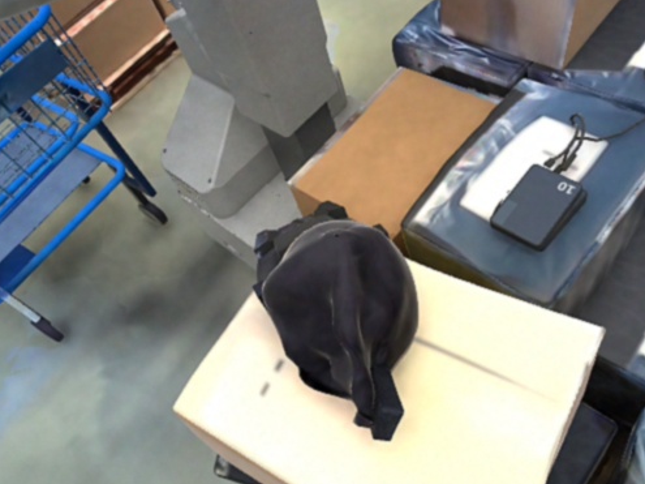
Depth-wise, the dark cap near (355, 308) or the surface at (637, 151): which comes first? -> dark cap near (355, 308)
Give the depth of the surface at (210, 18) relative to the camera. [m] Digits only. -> 1.017
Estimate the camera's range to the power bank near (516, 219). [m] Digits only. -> 0.729
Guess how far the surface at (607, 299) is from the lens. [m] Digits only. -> 0.843
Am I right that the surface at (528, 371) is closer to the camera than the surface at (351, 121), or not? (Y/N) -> Y
